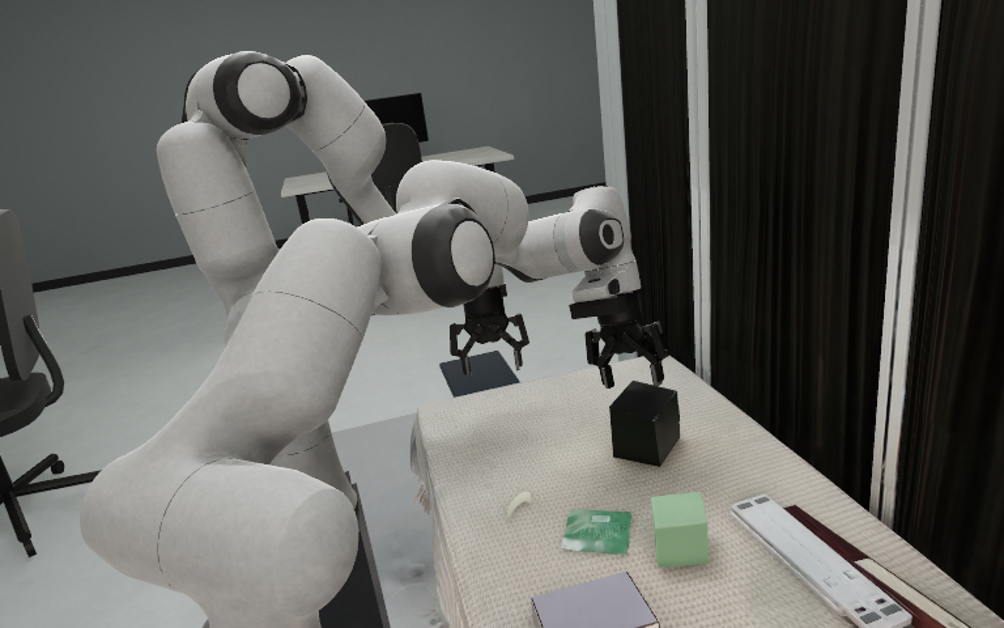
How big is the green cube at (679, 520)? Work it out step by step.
Physical size ≈ 9.3 cm
Edges: (677, 494), (684, 564)
Size in the image = sqrt((684 - 677)^2 + (564 - 494)^2) = 70 px
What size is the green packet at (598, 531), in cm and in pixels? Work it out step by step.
Physical size ≈ 9.4 cm
Edges: (566, 529), (630, 533)
Size in the image = sqrt((630 - 566)^2 + (533 - 529)^2) = 64 px
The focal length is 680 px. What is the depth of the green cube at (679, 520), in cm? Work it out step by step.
Depth = focal length * physical size / size in the image = 680 * 9.3 / 70 = 90.3 cm
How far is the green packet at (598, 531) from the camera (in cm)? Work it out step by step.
Depth = focal length * physical size / size in the image = 680 * 9.4 / 64 = 99.9 cm
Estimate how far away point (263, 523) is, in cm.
48.6
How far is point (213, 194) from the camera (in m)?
0.90
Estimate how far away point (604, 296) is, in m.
1.07
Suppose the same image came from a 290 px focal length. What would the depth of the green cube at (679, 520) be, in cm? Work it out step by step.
Depth = focal length * physical size / size in the image = 290 * 9.3 / 70 = 38.5 cm
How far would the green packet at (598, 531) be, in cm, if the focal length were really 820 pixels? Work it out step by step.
Depth = focal length * physical size / size in the image = 820 * 9.4 / 64 = 120.4 cm
